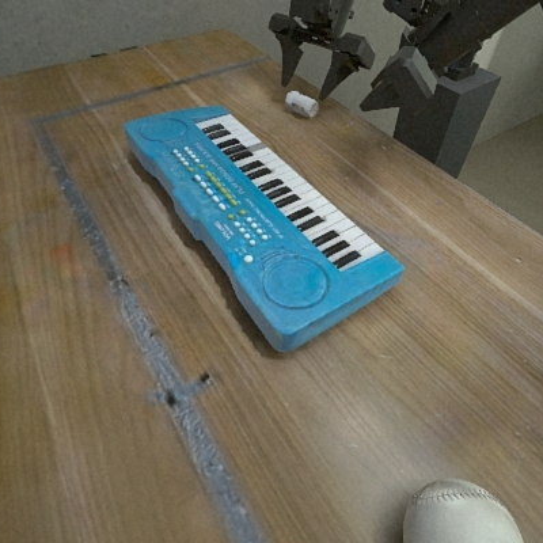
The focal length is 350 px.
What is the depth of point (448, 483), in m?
0.232
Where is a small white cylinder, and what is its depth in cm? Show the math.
Location: (293, 98)
Opposite edges: (286, 98), (317, 110)
Size in pixels = √((317 − 286)² + (110 − 98)²) = 33 px
Physical size ≈ 5.9 cm
Distance from the camera = focal length × physical size ÷ size in pixels = 350 × 5.9 ÷ 33 = 62.6 cm
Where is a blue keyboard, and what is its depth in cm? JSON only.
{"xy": [258, 245], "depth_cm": 36.6}
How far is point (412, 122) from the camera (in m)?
0.817
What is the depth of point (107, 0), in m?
0.728
